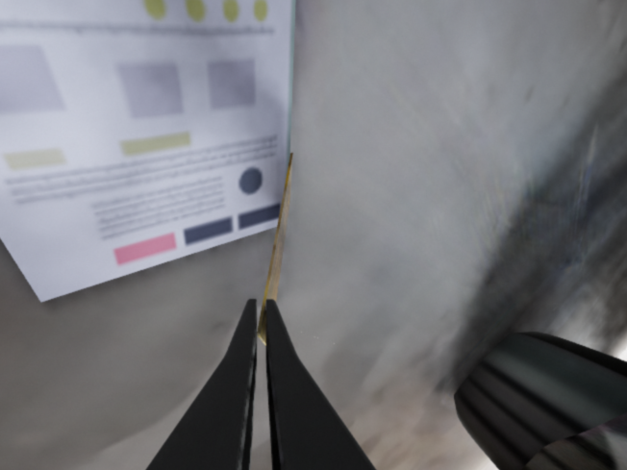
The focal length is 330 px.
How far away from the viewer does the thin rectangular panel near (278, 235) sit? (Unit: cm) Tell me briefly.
14 centimetres.
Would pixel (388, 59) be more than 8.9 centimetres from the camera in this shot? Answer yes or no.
yes
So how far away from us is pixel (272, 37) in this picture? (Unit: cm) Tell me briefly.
Around 15 centimetres.
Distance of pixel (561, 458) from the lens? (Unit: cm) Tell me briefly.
Approximately 34 centimetres.
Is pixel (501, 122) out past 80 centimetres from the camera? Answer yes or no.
no
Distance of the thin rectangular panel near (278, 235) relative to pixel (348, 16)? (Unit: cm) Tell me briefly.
Best guess: 12 centimetres.
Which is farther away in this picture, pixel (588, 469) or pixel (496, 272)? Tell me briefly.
Pixel (496, 272), it's more distant.
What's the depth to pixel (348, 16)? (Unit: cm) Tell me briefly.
It's 17 centimetres away.
